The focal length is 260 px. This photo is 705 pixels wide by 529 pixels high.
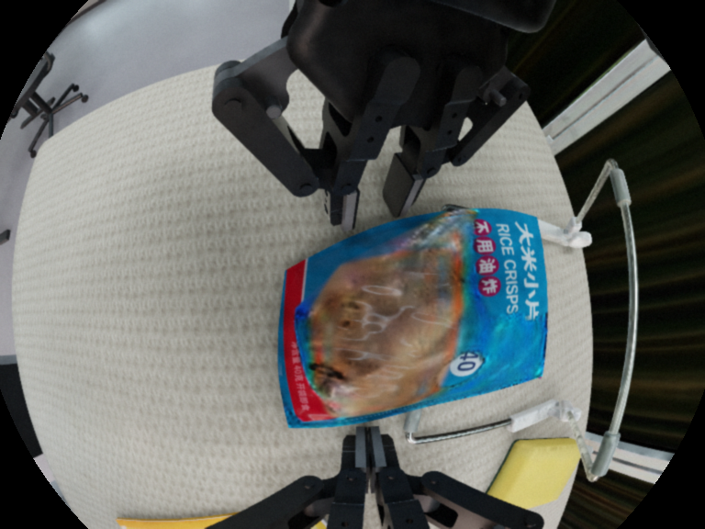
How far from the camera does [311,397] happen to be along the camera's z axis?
117 millimetres

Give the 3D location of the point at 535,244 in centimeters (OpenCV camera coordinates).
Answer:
(13.2, -1.4, 15.3)

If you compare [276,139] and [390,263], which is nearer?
[276,139]

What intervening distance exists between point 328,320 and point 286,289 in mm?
32

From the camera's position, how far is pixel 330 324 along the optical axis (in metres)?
0.124

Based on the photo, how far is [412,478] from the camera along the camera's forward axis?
0.285 feet

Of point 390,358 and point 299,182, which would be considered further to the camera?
point 390,358

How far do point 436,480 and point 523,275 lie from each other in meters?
0.132

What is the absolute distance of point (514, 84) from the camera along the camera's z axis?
8.0 cm

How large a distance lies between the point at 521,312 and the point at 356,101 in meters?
0.151

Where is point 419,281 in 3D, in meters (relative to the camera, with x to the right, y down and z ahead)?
(0.034, 0.009, 0.128)

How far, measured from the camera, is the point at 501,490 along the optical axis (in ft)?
0.411

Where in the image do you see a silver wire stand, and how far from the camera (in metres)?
[564, 415], 0.128 metres

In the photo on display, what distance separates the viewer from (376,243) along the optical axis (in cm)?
14.0

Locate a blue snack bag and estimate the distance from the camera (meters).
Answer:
(336, 355), 0.118 meters

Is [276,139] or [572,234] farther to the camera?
[572,234]

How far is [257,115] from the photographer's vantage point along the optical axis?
2.44 inches

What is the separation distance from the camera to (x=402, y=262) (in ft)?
0.433
